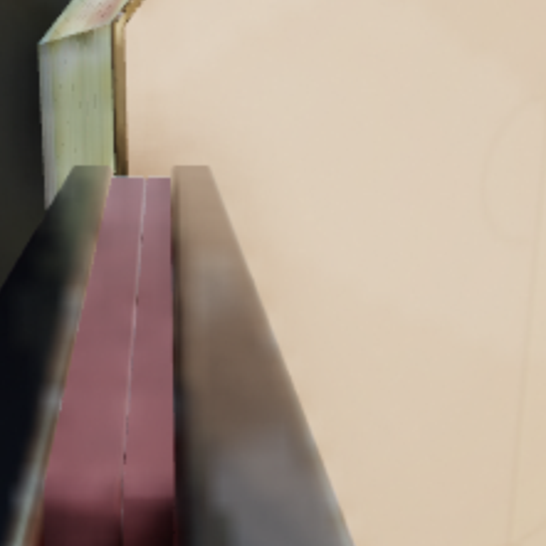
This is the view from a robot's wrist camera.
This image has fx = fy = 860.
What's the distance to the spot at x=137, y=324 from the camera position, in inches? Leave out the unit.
1.8
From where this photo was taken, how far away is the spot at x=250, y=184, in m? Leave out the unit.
0.090
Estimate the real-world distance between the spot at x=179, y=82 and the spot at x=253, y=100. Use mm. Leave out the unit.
9
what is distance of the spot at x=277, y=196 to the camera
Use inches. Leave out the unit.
3.7
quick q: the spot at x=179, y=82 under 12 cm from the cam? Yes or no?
Yes
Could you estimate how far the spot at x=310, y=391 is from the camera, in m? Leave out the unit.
0.106
